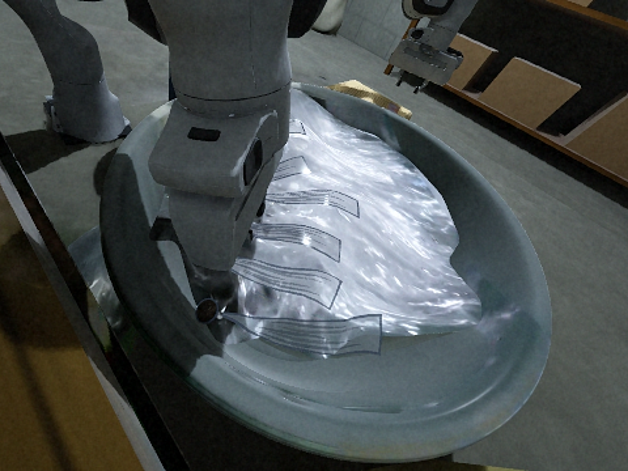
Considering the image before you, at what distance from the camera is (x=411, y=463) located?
1.388ft

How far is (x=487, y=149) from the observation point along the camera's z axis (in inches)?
69.12

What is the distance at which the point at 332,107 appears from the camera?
0.535 metres

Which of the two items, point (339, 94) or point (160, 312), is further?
point (339, 94)

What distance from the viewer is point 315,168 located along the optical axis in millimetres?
405

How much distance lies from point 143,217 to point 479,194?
1.749 ft

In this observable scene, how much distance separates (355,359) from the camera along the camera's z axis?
45.7 cm

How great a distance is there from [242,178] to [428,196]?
39.7 cm

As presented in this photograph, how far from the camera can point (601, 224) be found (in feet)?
5.133

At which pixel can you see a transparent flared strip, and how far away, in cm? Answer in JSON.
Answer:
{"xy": [296, 232], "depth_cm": 29.6}

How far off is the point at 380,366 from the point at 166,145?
1.338ft

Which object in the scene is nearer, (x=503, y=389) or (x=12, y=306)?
(x=12, y=306)

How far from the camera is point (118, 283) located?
7.08 inches

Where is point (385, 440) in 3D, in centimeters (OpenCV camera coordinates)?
(4.8, 15.3, 19.4)

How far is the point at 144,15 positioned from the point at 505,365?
0.433m

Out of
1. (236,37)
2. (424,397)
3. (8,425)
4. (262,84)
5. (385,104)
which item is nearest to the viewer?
(8,425)

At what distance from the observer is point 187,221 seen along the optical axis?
0.519 ft

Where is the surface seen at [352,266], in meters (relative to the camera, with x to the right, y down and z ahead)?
(0.038, 0.036, 0.300)
